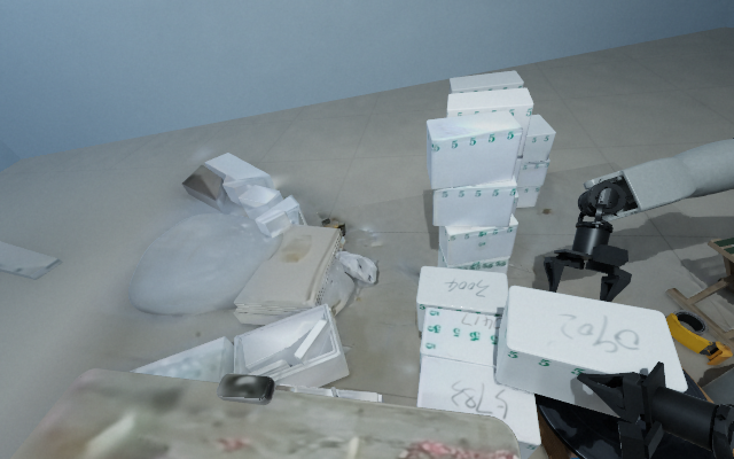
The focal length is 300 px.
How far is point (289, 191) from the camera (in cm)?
208.0
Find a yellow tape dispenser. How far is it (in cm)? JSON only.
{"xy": [689, 339], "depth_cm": 97.8}
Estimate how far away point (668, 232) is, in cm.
134.7
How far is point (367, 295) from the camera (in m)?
1.34
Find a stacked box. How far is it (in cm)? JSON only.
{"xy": [474, 140], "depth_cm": 84.8}
